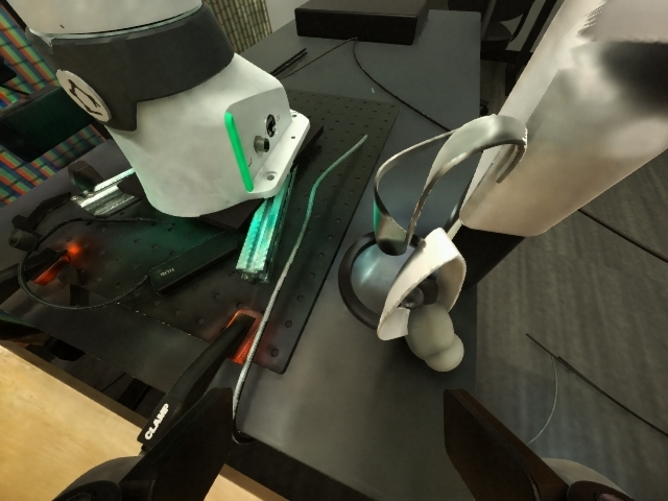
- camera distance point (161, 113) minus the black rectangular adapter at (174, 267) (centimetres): -5.2
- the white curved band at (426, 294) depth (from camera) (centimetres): 16.2
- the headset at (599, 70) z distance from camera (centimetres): 7.7
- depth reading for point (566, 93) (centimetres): 8.3
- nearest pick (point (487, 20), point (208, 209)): point (208, 209)
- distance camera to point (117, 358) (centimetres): 20.8
